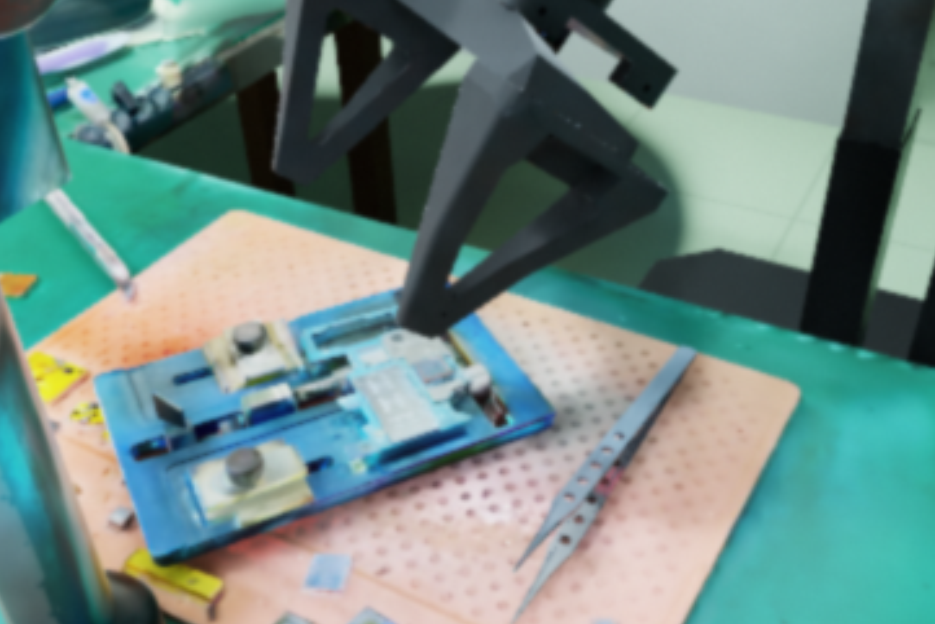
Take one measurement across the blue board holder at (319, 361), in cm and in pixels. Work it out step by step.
Physical size: about 13.0 cm
Opposite edges: (121, 474), (497, 339)
Size in pixels = sqrt((497 - 121)^2 + (474 - 339)^2) = 400 px
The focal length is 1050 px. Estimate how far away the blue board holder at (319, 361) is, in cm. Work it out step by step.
Depth = focal length * physical size / size in pixels = 1050 * 13.0 / 400 = 34.1 cm
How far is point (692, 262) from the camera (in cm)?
130.9
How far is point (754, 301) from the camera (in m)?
1.24
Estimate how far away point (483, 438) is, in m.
0.33
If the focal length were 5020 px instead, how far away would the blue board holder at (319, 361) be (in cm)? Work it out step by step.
Depth = focal length * physical size / size in pixels = 5020 * 13.0 / 400 = 163.2 cm
